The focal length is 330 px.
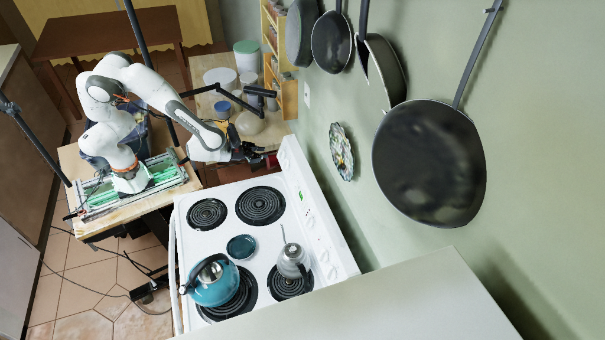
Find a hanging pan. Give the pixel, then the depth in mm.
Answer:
(394, 69), 732 mm

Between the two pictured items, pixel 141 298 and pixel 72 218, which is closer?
pixel 72 218

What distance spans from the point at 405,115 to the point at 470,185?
0.178m

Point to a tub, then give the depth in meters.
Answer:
(249,51), 2.269 meters

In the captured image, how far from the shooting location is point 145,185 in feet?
5.437

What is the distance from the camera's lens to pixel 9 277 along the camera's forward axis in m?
1.969

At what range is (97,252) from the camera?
7.943 feet

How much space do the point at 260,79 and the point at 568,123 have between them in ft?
7.020

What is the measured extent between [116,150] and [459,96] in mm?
1381

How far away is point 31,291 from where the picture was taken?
2173 mm

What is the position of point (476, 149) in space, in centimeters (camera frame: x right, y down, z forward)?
(30.7, -3.6, 58.7)

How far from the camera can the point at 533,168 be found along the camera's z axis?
50.1cm

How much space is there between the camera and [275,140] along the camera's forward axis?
194.4 cm

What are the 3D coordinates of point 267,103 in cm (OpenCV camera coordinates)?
(-21.8, -41.9, 209.8)

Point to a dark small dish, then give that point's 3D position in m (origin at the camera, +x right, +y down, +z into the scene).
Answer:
[244, 242], at (-0.256, 0.322, 1.466)

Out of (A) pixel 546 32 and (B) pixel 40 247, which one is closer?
(A) pixel 546 32

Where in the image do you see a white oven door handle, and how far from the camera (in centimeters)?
[171, 257], 149.5 centimeters

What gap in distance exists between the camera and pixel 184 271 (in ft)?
4.508

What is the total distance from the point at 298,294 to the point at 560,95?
3.621 feet

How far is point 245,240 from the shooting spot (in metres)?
1.474

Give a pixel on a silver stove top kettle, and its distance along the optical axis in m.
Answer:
[292, 274], 1.323 m

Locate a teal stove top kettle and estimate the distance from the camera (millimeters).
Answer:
(227,288), 1227 millimeters

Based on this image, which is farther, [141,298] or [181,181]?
[141,298]
